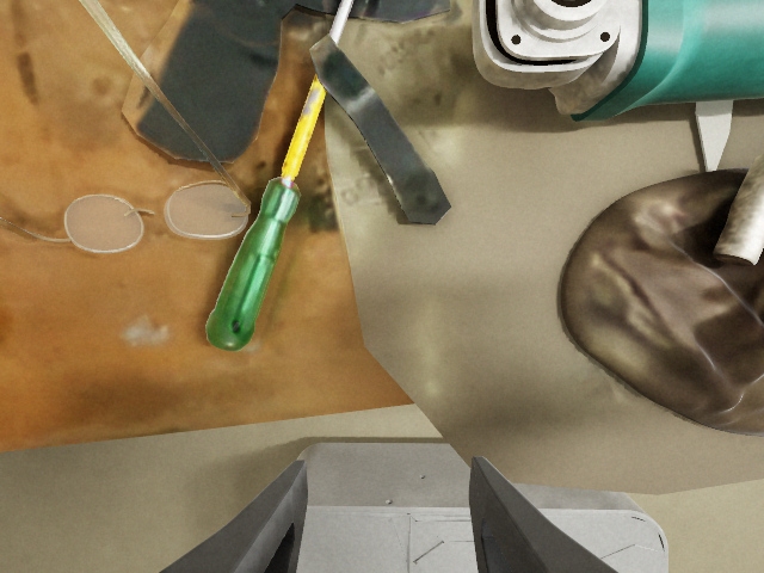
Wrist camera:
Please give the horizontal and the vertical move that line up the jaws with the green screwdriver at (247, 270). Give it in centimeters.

left 8.7cm, up 1.6cm

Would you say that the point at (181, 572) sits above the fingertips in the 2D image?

no

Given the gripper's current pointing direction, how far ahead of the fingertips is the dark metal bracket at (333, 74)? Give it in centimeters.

18.1cm

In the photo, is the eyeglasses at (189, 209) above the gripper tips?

yes

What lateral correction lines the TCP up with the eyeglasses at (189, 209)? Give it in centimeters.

left 13.5cm

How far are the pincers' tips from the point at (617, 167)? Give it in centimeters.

24.9cm

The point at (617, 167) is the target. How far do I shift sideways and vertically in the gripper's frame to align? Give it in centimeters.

right 14.6cm, up 7.3cm

